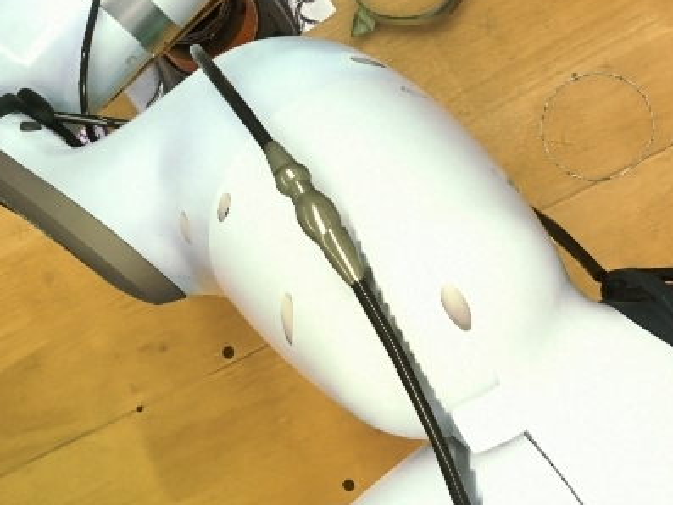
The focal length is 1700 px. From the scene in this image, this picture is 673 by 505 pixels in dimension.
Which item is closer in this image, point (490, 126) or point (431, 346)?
point (431, 346)

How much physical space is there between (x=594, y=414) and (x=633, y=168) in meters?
0.67

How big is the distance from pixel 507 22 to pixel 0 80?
540mm

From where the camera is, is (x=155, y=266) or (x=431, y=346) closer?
(x=431, y=346)

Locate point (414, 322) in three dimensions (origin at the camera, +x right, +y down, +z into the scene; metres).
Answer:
(0.025, 0.023, 0.555)

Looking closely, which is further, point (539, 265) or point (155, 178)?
point (155, 178)

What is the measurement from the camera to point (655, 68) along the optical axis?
1.23m

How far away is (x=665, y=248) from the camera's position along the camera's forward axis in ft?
3.98

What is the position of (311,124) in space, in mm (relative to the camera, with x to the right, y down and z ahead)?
(-9, -45, 603)

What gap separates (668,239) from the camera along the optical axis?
121.2 cm

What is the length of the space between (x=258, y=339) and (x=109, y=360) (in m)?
0.11

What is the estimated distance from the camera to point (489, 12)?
1.26 m

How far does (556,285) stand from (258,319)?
107 millimetres

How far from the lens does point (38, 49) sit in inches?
31.66

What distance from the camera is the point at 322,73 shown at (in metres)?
0.63

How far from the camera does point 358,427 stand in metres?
1.23

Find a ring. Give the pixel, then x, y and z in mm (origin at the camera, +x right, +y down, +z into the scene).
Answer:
(448, 9), at (81, -177, 1246)

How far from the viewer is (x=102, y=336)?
1.26 m
